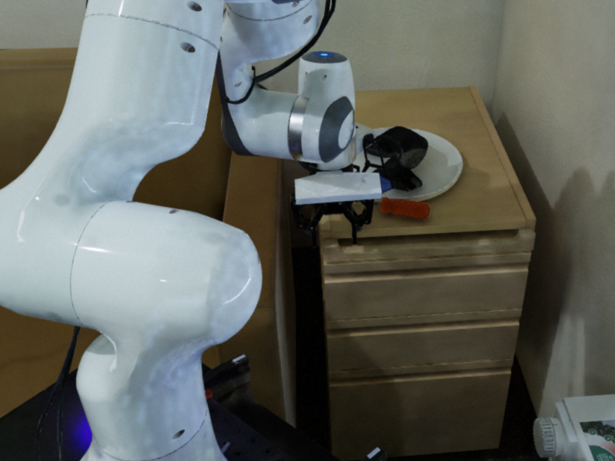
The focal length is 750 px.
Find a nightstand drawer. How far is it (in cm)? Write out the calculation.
Position in the image: (382, 406)
Opposite edges: (330, 416), (505, 403)
Size in the image = √((505 - 330)² + (416 - 403)²) = 175 px
Real size ≈ 38.2 cm
Distance = focal length · real size / size in the image = 750 · 38.2 / 175 = 163.7 cm
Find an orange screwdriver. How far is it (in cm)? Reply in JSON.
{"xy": [396, 208], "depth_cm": 135.0}
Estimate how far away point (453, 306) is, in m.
1.44
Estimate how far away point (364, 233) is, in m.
1.34
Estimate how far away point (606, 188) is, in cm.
128.3
